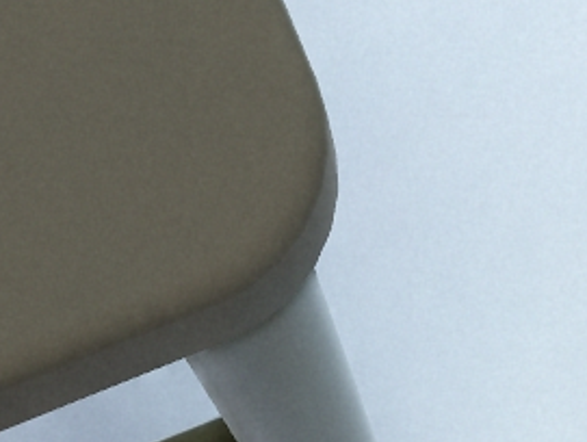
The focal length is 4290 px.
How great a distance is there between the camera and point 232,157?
3.488 feet

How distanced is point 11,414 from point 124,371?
3.0cm

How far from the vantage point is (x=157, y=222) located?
1060mm

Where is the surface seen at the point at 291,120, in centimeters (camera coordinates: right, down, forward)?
(-0.1, -2.5, 106.5)

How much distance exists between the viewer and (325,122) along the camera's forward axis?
107.1cm

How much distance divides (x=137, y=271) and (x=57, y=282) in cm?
2.0

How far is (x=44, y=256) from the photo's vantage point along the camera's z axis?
3.476 ft

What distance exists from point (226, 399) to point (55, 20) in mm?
178

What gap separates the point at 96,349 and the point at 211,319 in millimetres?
31

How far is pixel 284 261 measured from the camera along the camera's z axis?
1.065m

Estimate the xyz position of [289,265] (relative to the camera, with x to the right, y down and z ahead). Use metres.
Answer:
(-0.001, 0.011, 1.071)

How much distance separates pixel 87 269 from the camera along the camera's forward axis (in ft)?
3.470

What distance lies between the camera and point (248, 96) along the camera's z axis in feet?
3.502

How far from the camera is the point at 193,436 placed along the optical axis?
1.303m

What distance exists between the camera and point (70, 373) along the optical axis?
1066mm

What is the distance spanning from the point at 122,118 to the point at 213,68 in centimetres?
2.6

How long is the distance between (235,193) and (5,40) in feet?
0.235

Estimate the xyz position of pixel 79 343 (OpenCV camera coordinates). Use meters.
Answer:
(-0.053, 0.030, 1.055)
